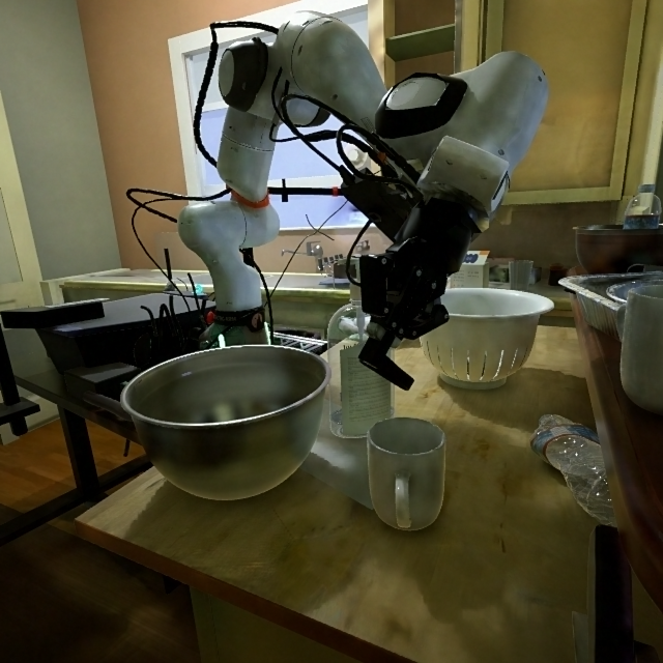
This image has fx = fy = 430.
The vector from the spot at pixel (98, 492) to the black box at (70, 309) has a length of one hundred twenty-two centimetres.
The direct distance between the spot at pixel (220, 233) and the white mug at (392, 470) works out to sixty-eight centimetres.
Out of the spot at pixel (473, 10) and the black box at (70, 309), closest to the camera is the black box at (70, 309).
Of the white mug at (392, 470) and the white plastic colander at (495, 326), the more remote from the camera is the white plastic colander.
